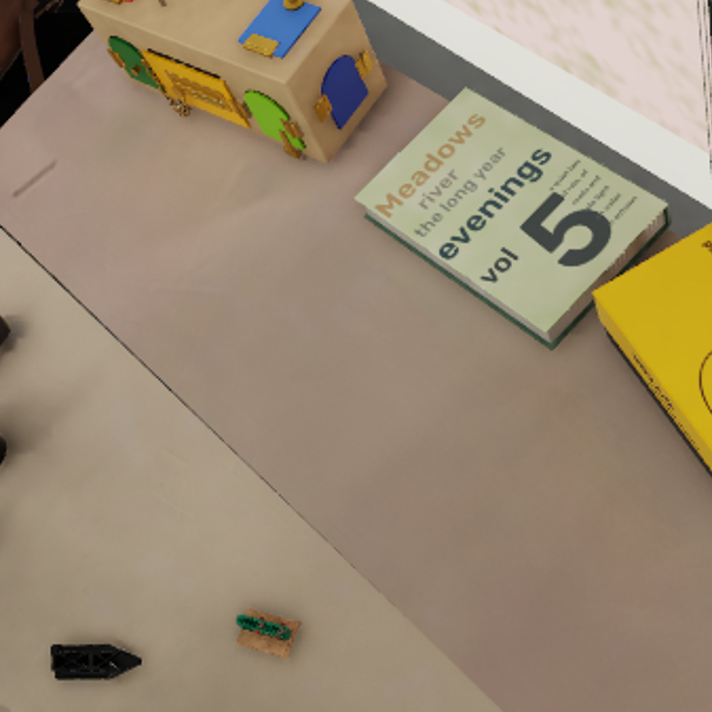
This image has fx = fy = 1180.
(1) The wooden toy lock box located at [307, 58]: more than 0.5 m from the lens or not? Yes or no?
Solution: Yes
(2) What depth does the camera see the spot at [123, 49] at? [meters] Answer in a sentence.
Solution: It's roughly 1.277 m from the lens.
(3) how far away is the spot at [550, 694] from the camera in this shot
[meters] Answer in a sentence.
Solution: It's roughly 0.912 m from the lens.
